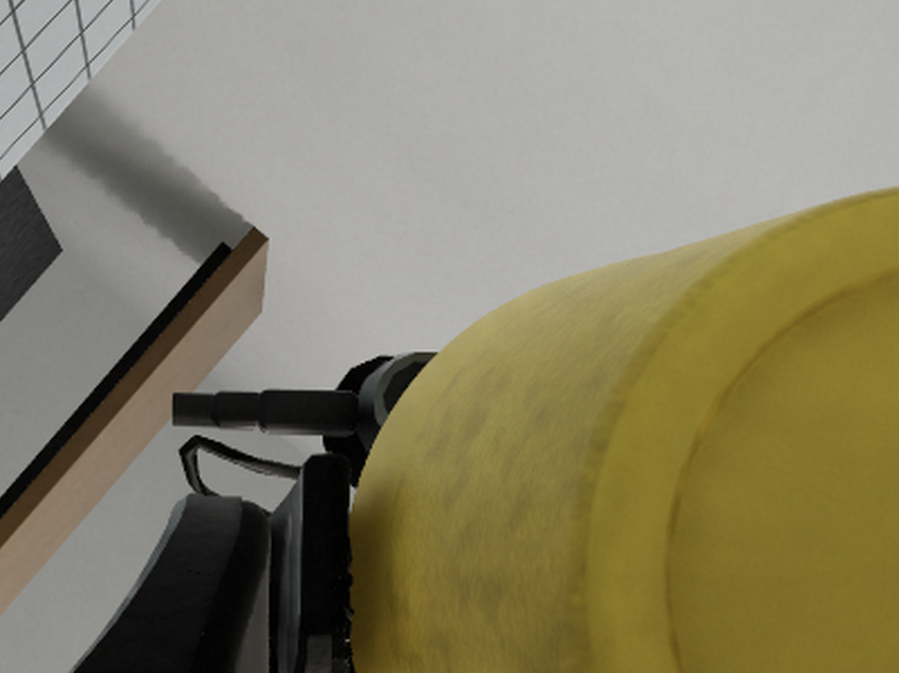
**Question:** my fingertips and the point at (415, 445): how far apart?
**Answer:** 0.049 m

